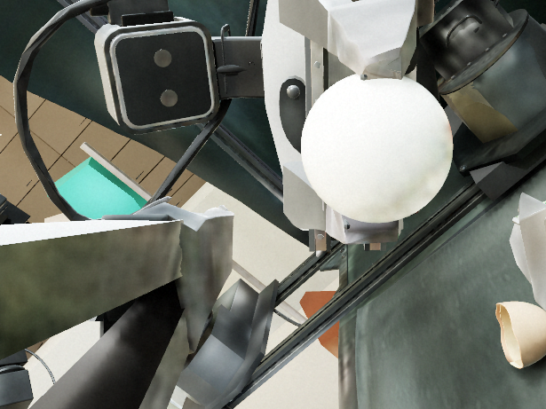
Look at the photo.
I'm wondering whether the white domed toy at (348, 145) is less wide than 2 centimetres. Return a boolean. false
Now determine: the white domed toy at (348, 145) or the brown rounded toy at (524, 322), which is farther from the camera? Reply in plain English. The brown rounded toy, I'd say.
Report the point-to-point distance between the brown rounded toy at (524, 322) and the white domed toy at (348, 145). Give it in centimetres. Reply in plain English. I get 30.7 centimetres.
